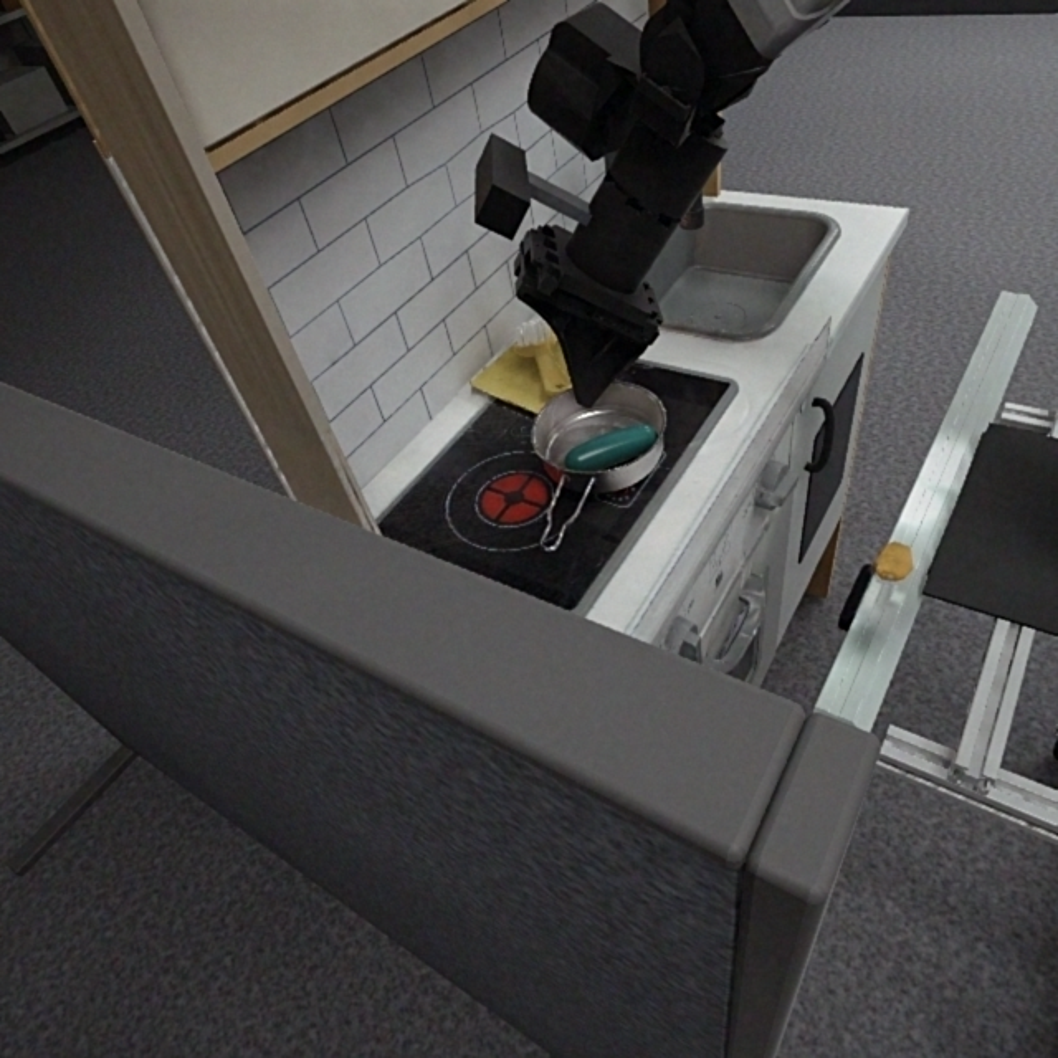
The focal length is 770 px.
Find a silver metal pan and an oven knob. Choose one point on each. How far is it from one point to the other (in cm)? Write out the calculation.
Silver metal pan: at (627, 405), depth ≈ 59.9 cm
Oven knob: at (772, 488), depth ≈ 63.1 cm
Offset in the image plane ≈ 13.7 cm
Depth offset = 63.1 − 59.9 = 3.2 cm
Distance = √(offset in the image plane² + depth offset²) = √(13.7² + 3.2²) = 14.1 cm
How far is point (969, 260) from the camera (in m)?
1.831
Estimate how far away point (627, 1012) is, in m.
0.398
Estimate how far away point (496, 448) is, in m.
0.639
